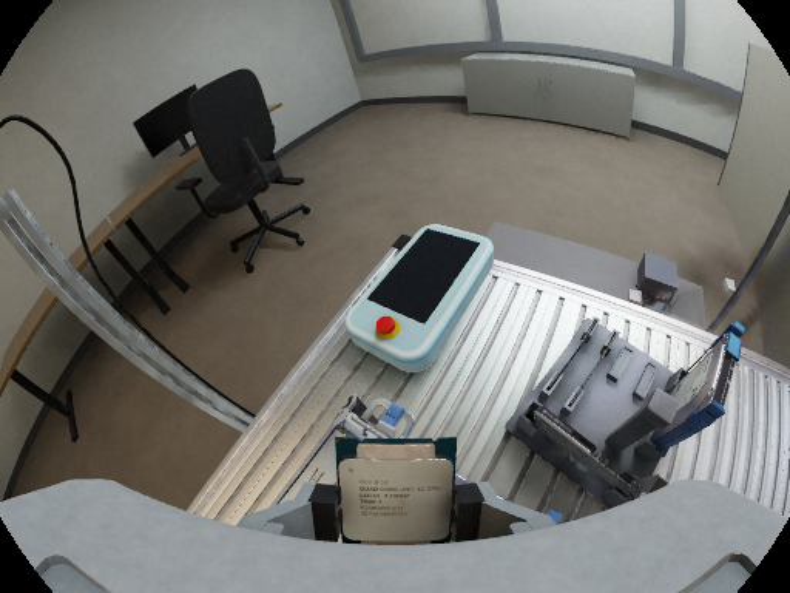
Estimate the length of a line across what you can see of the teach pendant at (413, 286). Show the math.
Real size ≈ 15.2 cm
Endpoints: (385, 267), (461, 318)
Apparent size = √((461 − 385)² + (318 − 267)²) = 92 px
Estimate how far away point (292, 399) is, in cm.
45.2
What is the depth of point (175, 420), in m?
1.22
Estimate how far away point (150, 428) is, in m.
1.22
